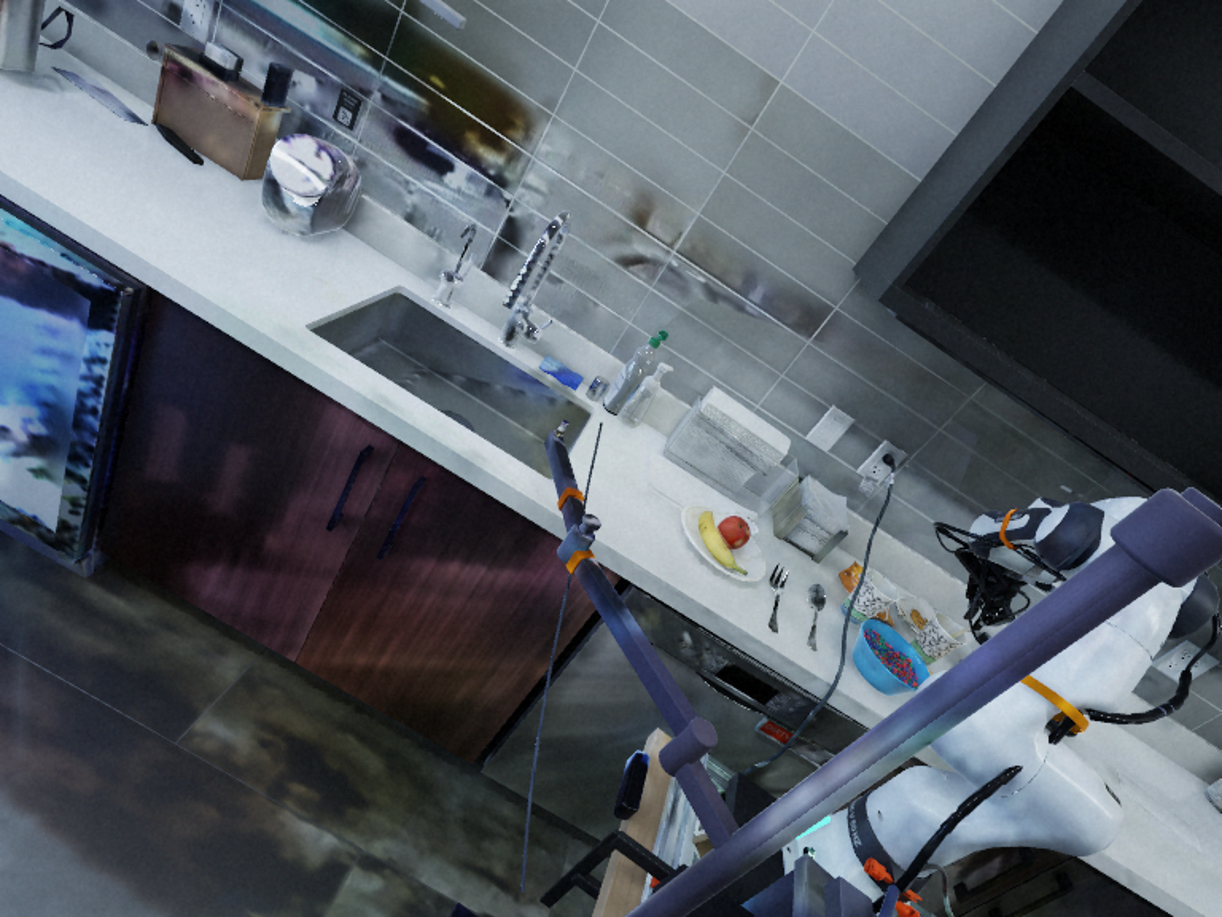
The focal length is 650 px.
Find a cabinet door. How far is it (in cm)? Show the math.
Pixel: (280, 486)
Edges: (127, 420), (351, 548)
Apparent size = √((351 - 127)² + (548 - 420)²) = 258 px
True size ≈ 52.2 cm
Depth = focal length · true size / apparent size = 650 · 52.2 / 258 = 131.5 cm
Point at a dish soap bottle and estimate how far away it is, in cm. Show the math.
Pixel: (616, 395)
Edges: (607, 412), (662, 329)
Apparent size = √((662 - 607)² + (412 - 329)²) = 100 px
True size ≈ 24.9 cm
Depth = focal length · true size / apparent size = 650 · 24.9 / 100 = 161.8 cm
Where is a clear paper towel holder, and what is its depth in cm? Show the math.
Pixel: (764, 476)
Edges: (679, 423), (783, 491)
Apparent size = √((783 - 679)² + (491 - 423)²) = 124 px
True size ≈ 31.4 cm
Depth = focal length · true size / apparent size = 650 · 31.4 / 124 = 164.6 cm
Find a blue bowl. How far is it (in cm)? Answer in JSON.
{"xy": [872, 675], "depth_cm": 133.2}
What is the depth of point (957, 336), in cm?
121.1
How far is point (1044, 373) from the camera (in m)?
1.508
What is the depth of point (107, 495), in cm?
144.1
